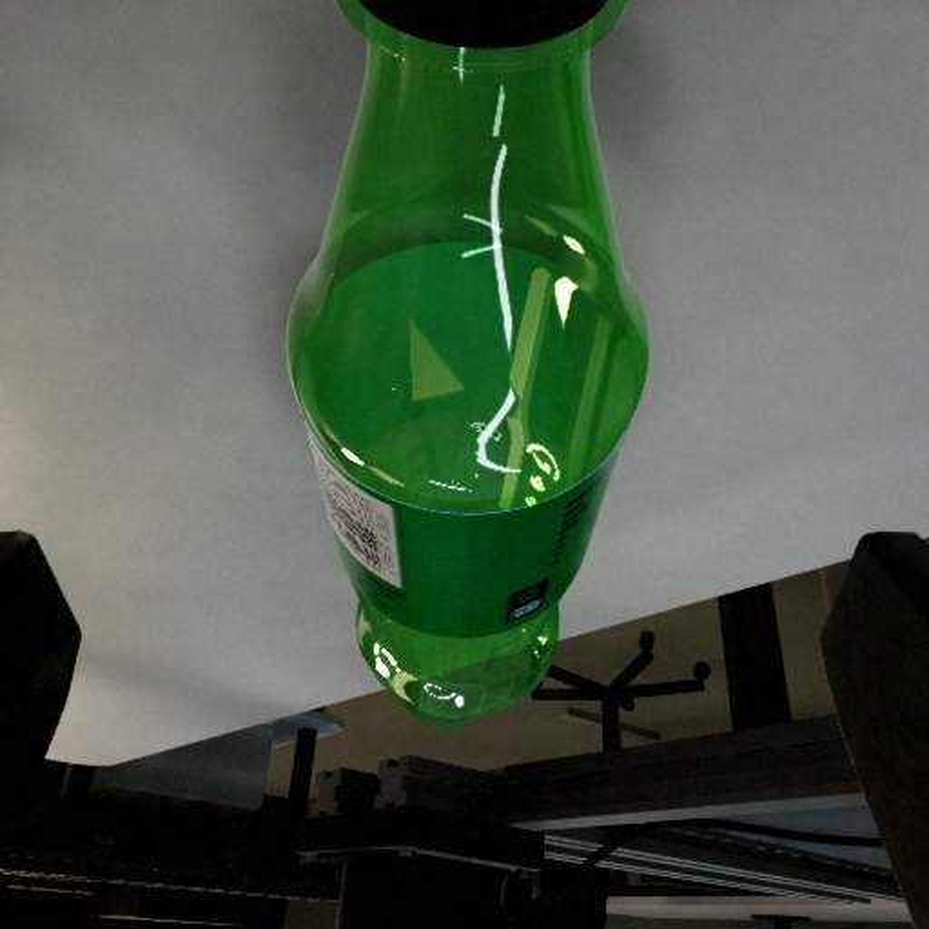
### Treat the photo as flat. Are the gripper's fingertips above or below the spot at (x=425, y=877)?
Above.

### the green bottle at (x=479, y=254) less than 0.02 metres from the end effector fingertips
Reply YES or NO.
NO.

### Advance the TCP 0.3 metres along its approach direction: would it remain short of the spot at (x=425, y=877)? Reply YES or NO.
NO.

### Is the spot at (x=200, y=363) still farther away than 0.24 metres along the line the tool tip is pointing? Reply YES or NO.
NO.

